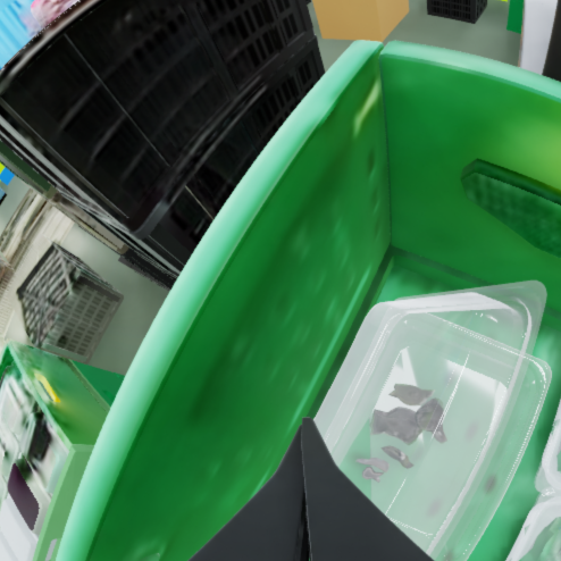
Determine the lateral and vertical displacement of the end effector required to align it with the spot at (x=412, y=248) in the tool frame. Reply in plain English.
Answer: 8.5cm right and 2.4cm up to line up with the spot at (x=412, y=248).
Exercise: find the lateral displacement from the fingertips to the spot at (x=88, y=144). Reply in plain English.
Answer: Should be 26.5cm left.
Determine the axial distance between the fingertips and the spot at (x=412, y=248). Reply in plain English.
Answer: About 16.9cm along the axis.
If the hand keeps moving straight where it points, how far until the fingertips are level with the spot at (x=88, y=144)? Reply in plain English.
Answer: 27.8cm along the approach axis.
Which vertical way does the arm shift, in its camera's picture, to aim straight at the spot at (x=88, y=144)? Reply in plain English.
Answer: Up.
